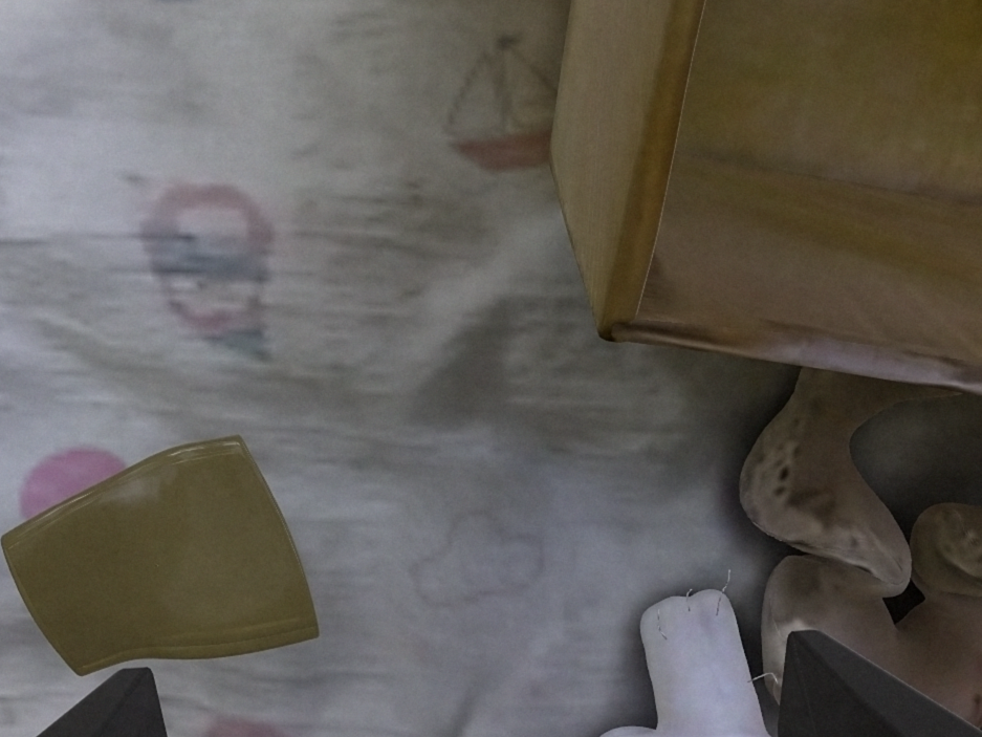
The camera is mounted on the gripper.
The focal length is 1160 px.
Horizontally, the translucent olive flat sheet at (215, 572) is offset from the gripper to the left.
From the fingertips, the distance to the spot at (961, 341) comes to 7.0 centimetres.
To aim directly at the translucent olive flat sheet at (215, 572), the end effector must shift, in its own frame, down.
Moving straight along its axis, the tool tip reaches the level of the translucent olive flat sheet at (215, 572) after 7.5 centimetres.
